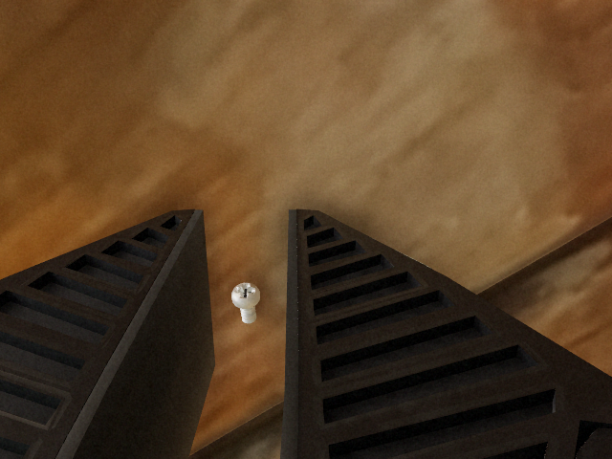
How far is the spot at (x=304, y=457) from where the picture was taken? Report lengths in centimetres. Roughly 3.2 cm
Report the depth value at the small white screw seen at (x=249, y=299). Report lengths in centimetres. Roughly 8.7 cm
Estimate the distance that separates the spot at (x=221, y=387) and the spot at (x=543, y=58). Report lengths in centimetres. Roughly 8.2 cm
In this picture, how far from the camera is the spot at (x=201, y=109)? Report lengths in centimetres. Roughly 8.1 cm
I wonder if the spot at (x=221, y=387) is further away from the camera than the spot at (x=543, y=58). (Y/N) Y
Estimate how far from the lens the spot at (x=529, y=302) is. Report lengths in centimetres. Roughly 9.5 cm
